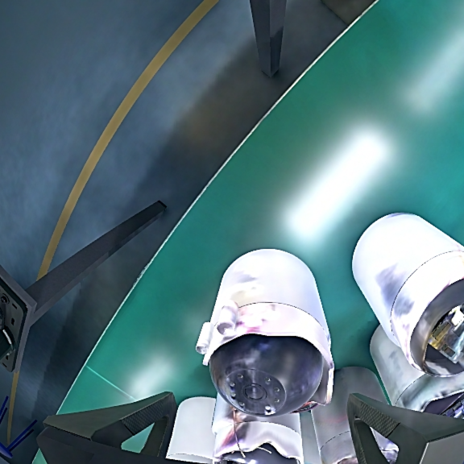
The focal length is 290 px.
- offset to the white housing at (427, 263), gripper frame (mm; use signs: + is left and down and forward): (-106, -71, +36)
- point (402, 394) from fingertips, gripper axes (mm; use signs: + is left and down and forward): (-122, +53, +73)
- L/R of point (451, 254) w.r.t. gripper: right
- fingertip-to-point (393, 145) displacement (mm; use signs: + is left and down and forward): (-115, -165, +107)
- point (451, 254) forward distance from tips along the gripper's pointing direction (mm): 32
